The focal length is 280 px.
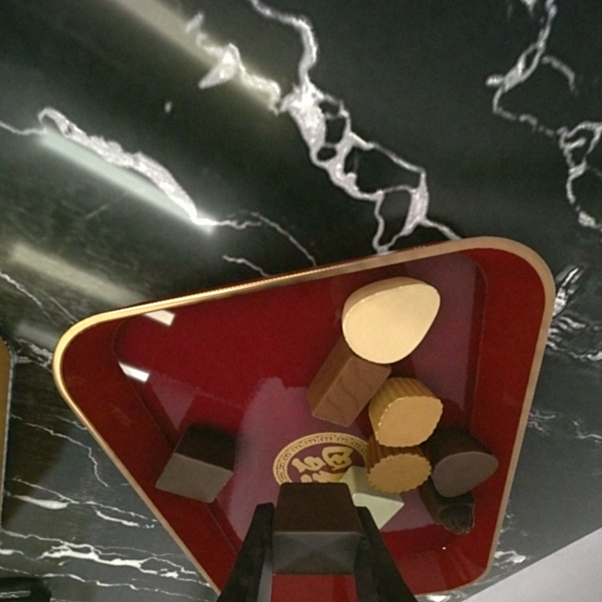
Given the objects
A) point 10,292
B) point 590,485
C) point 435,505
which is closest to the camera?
point 10,292

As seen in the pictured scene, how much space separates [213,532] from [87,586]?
0.448 feet

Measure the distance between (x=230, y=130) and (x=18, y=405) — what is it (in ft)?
0.503

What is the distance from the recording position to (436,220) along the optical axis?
100 mm

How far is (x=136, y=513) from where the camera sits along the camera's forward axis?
16.9 cm

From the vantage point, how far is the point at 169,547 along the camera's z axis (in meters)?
0.188

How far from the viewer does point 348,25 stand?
0.076 m

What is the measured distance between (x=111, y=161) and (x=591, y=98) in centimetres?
14.6

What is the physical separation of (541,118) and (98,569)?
346 millimetres

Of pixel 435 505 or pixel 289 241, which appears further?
pixel 435 505

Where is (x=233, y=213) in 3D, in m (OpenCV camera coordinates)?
(-0.023, -0.029, 0.096)

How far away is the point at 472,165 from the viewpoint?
3.66 inches

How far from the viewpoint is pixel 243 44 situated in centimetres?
7.7

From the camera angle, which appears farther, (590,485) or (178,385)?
(590,485)

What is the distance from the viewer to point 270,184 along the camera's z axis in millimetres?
92

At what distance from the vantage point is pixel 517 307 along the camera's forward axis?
0.329ft

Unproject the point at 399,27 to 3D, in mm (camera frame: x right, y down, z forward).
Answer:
(26, -73, 77)
